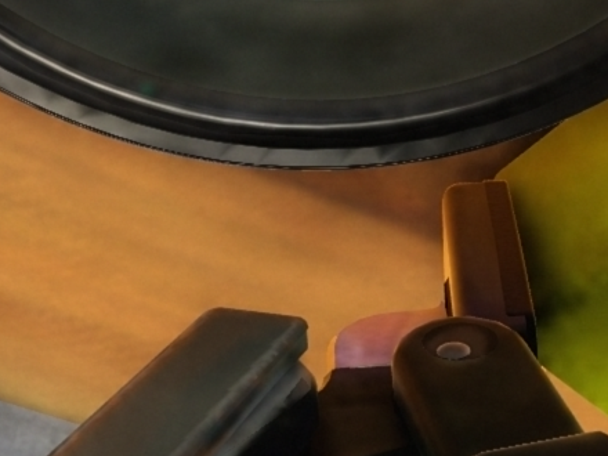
Depth reading at the spot at pixel <133, 4> (meters)?
=> It's 0.144 metres away.
Depth reading at the spot at pixel <433, 173> (meters)?
=> It's 0.176 metres away.
Depth reading at the spot at pixel <296, 180> (meters)?
=> It's 0.177 metres away.
Depth reading at the spot at pixel <485, 62> (meters)?
=> It's 0.137 metres away.
Depth reading at the spot at pixel <528, 318> (meters)?
=> It's 0.131 metres away.
Depth reading at the spot at pixel <26, 290> (meters)?
=> It's 0.190 metres away.
Find the real distance, not the image one, between the spot at pixel <433, 173> and the spot at pixel <528, 318>. Use meters.
=> 0.047 metres or so.
